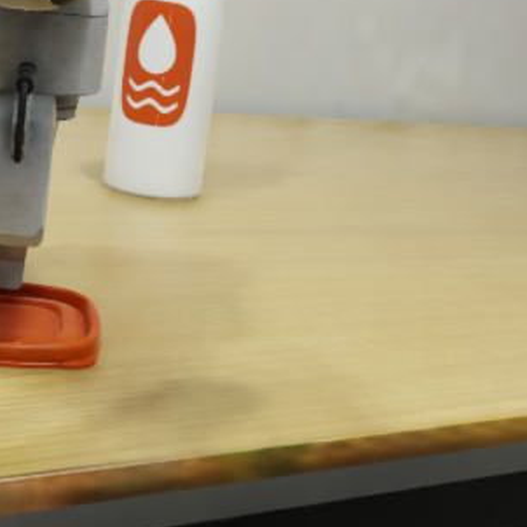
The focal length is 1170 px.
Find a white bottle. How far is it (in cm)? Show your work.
Pixel: (194, 4)
Edges: (117, 70), (216, 82)
Apparent size = √((216 - 117)² + (82 - 70)²) = 100 px
Actual size ≈ 8.9 cm
Depth = focal length × actual size / apparent size = 1170 × 8.9 / 100 = 104.1 cm
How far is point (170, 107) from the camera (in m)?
1.024
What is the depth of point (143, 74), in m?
1.020
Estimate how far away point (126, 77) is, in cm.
103.1
